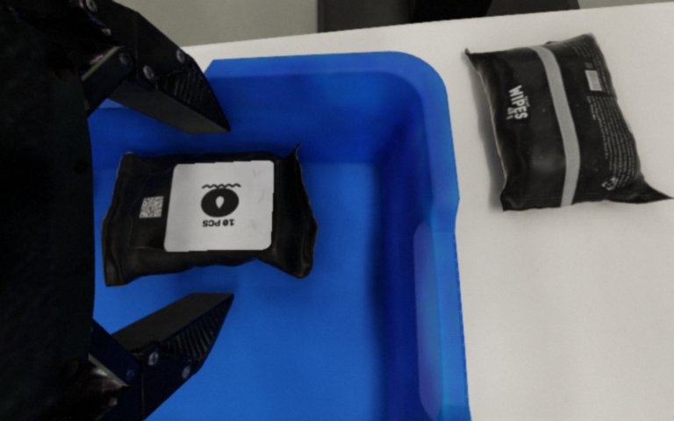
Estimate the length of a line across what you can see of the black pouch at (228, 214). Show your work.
Real size ≈ 13.3 cm
Opposite edges: (101, 222), (312, 210)
Size in the image = √((312 − 101)² + (222 − 210)²) = 211 px
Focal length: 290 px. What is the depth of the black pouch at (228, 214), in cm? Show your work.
Distance from the camera = focal length × real size ÷ size in the image = 290 × 13.3 ÷ 211 = 18.3 cm
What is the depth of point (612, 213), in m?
0.187
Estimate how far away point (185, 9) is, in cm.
127.2
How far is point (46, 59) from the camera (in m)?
0.062
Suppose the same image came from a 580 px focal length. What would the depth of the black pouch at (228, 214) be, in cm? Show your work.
Distance from the camera = focal length × real size ÷ size in the image = 580 × 13.3 ÷ 211 = 36.6 cm
